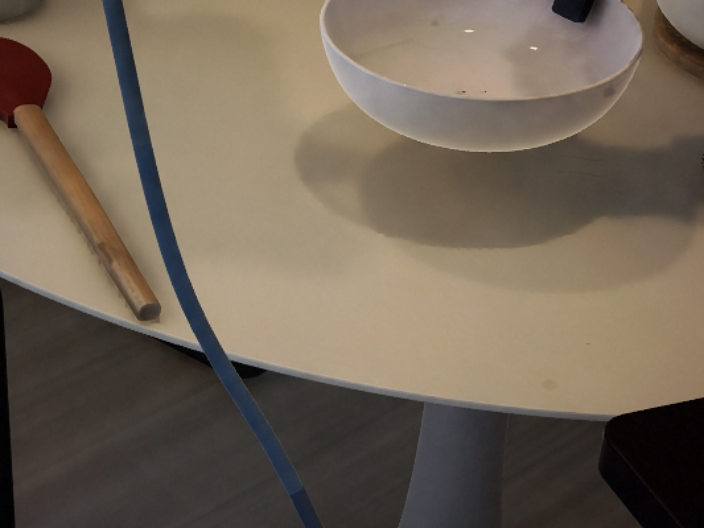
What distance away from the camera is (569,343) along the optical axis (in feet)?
2.754

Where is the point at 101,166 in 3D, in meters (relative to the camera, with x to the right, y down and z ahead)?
(-0.144, -0.056, 0.959)

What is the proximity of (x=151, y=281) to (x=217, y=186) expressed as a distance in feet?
0.345

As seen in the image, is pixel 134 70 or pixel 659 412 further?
pixel 659 412

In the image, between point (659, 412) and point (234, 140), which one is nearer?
point (659, 412)

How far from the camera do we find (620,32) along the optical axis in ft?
3.141

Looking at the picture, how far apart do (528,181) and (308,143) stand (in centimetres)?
13.3

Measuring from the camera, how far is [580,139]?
3.368 ft

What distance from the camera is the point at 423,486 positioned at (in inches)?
59.86

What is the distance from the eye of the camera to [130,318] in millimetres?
832

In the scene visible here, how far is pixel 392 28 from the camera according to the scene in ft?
3.265

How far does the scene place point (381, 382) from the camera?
802 mm

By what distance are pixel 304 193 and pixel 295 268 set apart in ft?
0.261

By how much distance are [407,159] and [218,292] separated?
18.4 cm

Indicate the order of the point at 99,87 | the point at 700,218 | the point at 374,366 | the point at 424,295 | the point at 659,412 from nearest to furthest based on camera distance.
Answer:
1. the point at 659,412
2. the point at 374,366
3. the point at 424,295
4. the point at 700,218
5. the point at 99,87

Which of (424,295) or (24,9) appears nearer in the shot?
(424,295)

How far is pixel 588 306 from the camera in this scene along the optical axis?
2.852ft

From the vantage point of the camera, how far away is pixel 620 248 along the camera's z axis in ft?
3.020

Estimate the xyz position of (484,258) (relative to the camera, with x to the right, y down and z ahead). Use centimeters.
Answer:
(7.1, -0.3, 90.3)

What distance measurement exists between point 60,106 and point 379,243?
23.7 centimetres

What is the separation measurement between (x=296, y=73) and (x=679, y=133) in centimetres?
24.5

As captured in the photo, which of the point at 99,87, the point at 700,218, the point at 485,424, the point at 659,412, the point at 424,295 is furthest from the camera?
the point at 485,424

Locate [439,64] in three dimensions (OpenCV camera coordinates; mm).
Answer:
(51, -118, 989)
